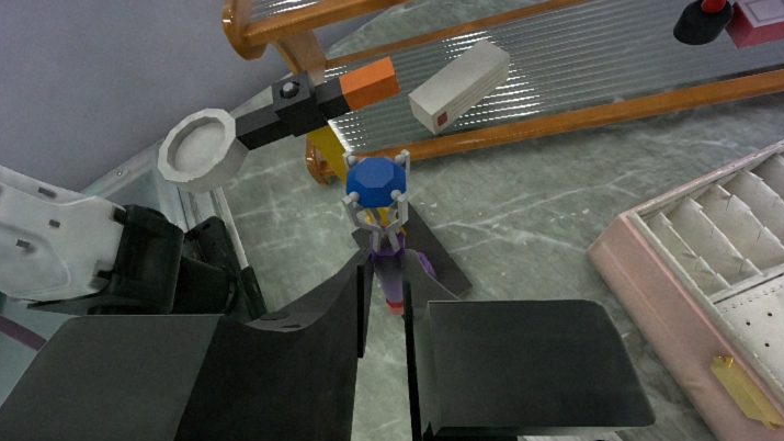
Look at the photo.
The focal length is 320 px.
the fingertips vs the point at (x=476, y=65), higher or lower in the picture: lower
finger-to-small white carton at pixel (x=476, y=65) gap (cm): 26.6
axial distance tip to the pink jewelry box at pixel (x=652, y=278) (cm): 2.0
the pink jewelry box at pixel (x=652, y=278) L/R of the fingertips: right
